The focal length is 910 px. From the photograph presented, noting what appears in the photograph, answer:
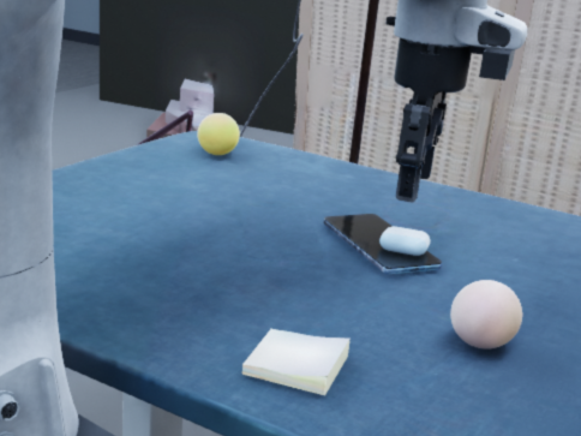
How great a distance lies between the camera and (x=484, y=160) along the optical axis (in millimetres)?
1924

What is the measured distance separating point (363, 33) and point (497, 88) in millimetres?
335

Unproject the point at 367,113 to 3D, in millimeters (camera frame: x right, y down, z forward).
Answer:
(170, -230, 2079)

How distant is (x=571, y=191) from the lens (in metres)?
1.815

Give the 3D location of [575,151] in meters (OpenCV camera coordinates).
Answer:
(0.538, -0.122, 1.792)

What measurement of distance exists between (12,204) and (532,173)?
148.0cm

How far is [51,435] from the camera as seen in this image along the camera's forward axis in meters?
0.577

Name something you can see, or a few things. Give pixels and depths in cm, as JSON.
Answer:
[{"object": "black tripod stand", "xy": [360, 109], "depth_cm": 176.9}, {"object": "black phone", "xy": [365, 236], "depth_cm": 108.2}, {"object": "pink ball", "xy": [479, 312], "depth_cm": 82.2}]

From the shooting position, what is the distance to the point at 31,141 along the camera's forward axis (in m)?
0.522

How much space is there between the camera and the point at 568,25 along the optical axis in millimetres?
1753

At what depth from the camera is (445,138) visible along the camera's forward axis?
1.971m

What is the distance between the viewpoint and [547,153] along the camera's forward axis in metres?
1.830

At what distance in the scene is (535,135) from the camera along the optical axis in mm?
1836
